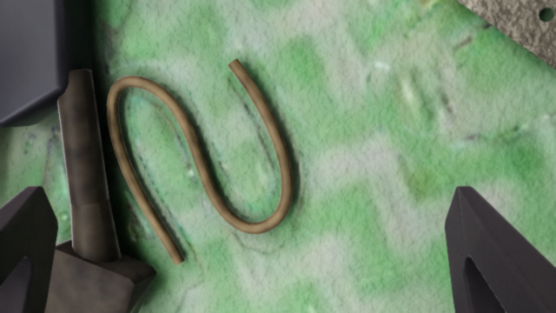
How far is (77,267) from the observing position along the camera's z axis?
25.2cm

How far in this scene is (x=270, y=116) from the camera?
9.54 inches

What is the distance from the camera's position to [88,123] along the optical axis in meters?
0.251

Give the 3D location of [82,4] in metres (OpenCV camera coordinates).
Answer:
(-0.086, -0.067, 0.252)

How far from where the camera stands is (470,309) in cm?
11.6

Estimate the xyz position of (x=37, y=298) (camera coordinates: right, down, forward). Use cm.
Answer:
(-5.1, 3.0, 12.1)

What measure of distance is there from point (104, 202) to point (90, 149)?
0.025 meters

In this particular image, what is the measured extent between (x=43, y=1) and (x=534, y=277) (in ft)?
0.722

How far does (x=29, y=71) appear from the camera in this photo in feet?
0.808

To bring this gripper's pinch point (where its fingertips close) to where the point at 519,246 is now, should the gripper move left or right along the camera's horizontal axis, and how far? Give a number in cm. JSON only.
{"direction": "right", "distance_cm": 4.8}

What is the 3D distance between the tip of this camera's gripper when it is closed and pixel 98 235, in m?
0.149

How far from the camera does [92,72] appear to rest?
261mm

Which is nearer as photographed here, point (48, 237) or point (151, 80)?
point (48, 237)

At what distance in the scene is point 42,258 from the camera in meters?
0.123

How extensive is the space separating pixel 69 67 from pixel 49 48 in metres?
0.011

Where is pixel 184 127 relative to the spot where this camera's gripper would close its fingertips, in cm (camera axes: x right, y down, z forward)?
(-3.5, -2.3, 12.4)

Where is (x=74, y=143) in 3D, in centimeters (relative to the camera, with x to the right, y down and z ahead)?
(-8.9, -0.6, 25.0)

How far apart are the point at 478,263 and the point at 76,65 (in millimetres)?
199

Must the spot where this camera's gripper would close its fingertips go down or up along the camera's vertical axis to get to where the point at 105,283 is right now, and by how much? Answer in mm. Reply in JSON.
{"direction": "down", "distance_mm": 45}

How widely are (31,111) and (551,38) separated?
21.4 cm

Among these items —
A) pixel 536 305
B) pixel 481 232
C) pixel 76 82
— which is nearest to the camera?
pixel 536 305

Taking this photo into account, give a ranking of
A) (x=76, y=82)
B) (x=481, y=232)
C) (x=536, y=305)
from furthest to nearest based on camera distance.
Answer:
(x=76, y=82)
(x=481, y=232)
(x=536, y=305)

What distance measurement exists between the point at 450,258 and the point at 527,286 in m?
0.037

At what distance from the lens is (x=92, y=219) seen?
0.833 ft

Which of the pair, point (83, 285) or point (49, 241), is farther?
point (83, 285)

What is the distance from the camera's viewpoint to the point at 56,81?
0.245 meters
